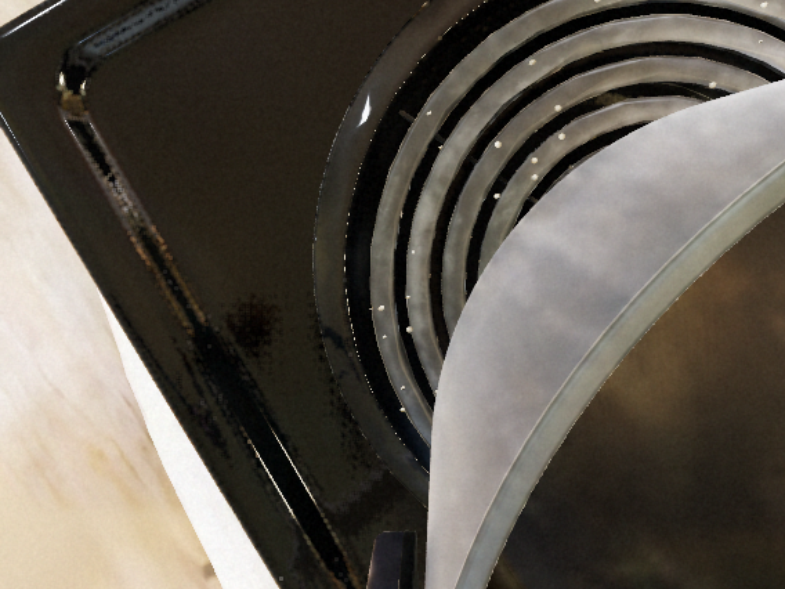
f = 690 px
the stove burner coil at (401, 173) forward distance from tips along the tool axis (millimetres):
124
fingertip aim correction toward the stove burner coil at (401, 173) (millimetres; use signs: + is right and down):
(-11, -68)
